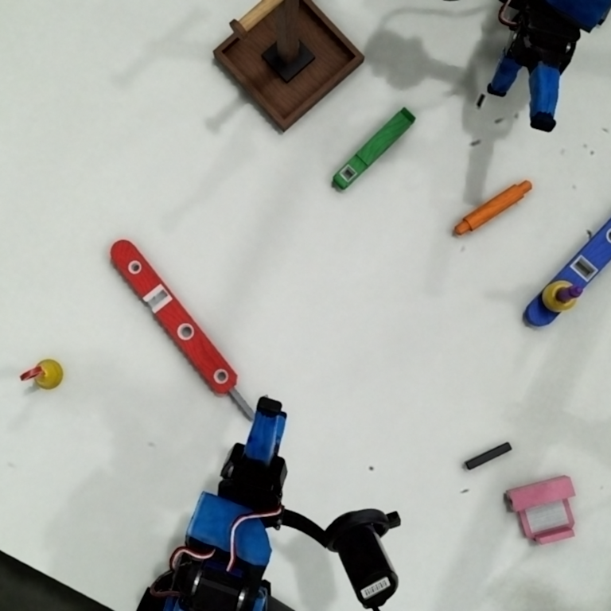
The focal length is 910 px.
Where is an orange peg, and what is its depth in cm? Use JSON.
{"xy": [490, 210], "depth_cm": 82.2}
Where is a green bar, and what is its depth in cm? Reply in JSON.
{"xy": [396, 128], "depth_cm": 83.3}
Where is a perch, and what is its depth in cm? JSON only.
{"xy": [296, 64], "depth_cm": 85.0}
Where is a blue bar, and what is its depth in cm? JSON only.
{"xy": [606, 251], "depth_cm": 81.2}
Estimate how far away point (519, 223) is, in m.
0.834
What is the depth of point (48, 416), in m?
0.850
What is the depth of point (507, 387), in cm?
82.3
